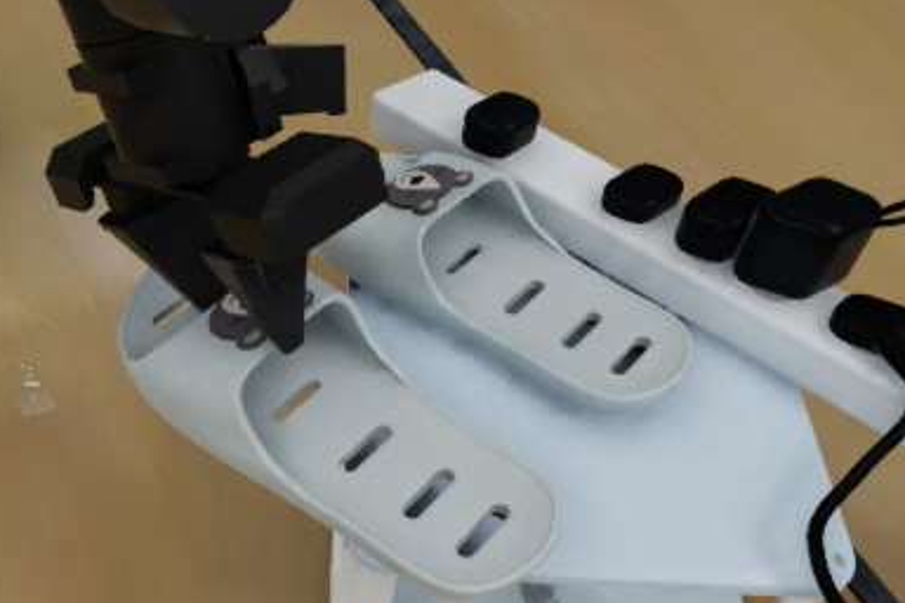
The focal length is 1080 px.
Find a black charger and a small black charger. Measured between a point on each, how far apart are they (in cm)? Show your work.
Black charger: at (719, 229), depth ≈ 57.3 cm
Small black charger: at (484, 123), depth ≈ 63.1 cm
Gap in the image plane ≈ 13.3 cm
Depth gap = 63.1 − 57.3 = 5.8 cm
Total distance = √(gap in the image plane² + depth gap²) = √(13.3² + 5.8²) = 14.5 cm
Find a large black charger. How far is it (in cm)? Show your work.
Pixel: (800, 220)
Edge pixels: (777, 295), (834, 181)
Size in the image = √((834 − 777)² + (295 − 181)²) = 127 px
Physical size ≈ 6.5 cm
Depth = focal length × physical size ÷ size in the image = 1080 × 6.5 ÷ 127 = 55.3 cm
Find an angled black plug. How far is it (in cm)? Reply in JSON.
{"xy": [875, 330], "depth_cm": 54.5}
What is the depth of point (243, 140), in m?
0.456
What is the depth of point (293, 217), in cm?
39.3
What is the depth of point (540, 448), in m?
0.546
